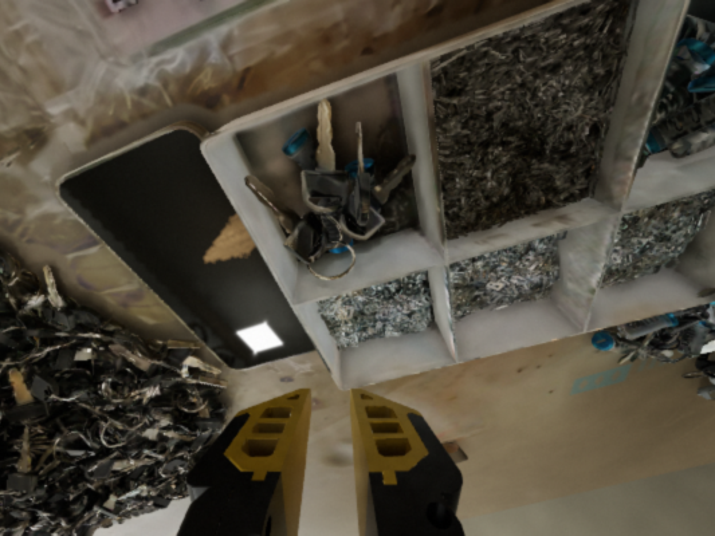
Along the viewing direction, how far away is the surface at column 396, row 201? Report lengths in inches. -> 6.8 in.
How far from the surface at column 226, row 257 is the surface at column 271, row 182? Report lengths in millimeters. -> 54 mm.
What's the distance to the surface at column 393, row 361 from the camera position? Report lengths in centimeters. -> 21.5 cm.
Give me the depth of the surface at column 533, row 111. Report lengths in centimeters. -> 13.4 cm.
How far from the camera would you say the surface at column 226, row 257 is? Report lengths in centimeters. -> 17.1 cm.
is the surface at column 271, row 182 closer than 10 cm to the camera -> No.
